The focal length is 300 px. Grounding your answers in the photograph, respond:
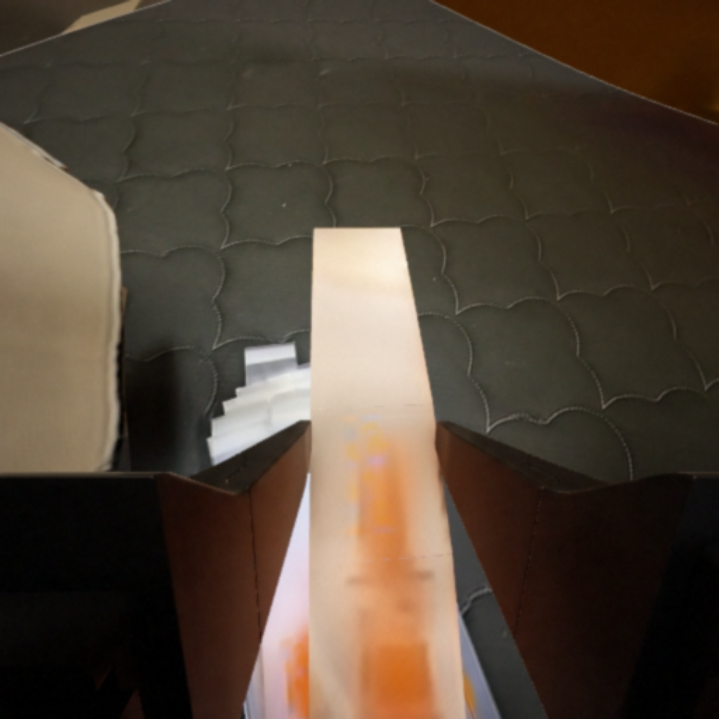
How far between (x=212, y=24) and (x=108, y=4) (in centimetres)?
29.1

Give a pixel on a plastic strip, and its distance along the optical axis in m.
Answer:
(377, 495), 0.101 m

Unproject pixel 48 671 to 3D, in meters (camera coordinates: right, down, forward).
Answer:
(-0.029, 0.029, 0.028)

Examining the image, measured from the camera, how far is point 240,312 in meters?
0.29

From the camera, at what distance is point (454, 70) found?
46.9cm

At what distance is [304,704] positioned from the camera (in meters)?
0.18

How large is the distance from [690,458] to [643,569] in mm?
341

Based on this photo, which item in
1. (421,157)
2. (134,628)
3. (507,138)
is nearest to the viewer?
(134,628)

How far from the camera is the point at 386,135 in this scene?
0.40m

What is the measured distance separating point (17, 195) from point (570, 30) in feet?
2.46

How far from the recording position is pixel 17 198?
0.457 feet

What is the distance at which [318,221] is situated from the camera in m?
0.34

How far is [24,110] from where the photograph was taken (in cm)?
36.9

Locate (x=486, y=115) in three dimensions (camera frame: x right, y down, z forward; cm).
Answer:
(18.3, -35.2, 43.0)

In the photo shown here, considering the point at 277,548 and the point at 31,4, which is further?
the point at 31,4

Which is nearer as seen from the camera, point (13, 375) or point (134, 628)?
point (134, 628)

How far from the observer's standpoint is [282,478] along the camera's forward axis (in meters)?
0.07

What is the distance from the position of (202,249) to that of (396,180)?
242mm
